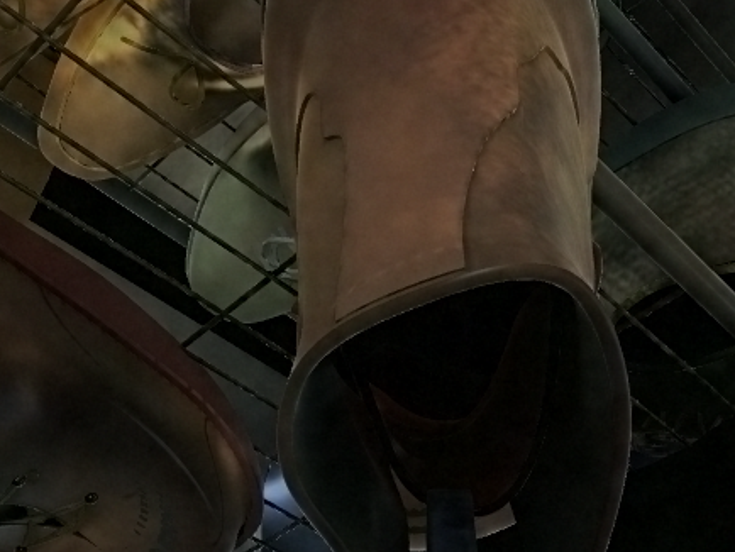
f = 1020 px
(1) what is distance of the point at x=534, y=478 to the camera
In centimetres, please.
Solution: 23.8 cm
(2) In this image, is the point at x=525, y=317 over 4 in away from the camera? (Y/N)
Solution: Y
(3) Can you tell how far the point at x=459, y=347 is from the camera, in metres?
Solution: 0.387 m
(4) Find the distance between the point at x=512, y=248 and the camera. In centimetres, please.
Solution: 15.1 cm
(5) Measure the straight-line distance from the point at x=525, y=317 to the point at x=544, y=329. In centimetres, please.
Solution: 2.2 cm
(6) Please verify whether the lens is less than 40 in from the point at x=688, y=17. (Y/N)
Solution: Y
